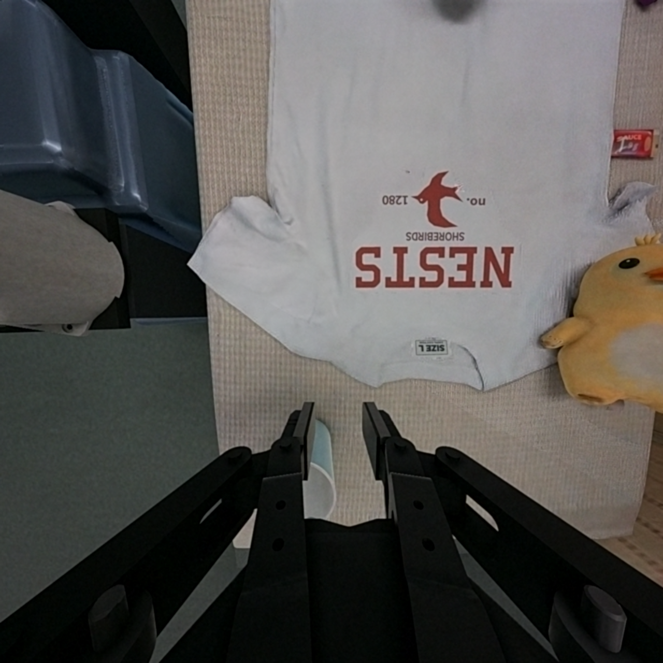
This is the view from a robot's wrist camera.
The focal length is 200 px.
- Work out how far the red packet at (630, 140) is from the camera's viewpoint. Use inches. Return JSON.
- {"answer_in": 10.9}
- Can you tell how far the point at (14, 203) is from the camera in inches? Return JSON.
- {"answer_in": 8.6}
- If I drew a straight line from the point at (287, 301) to the red packet at (630, 140), how long would it be in inches? Return JSON.
- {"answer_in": 21.0}
- Tell me how far into the scene the point at (310, 313) sits, measured from the camera. Use inches. Return JSON.
- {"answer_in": 11.9}
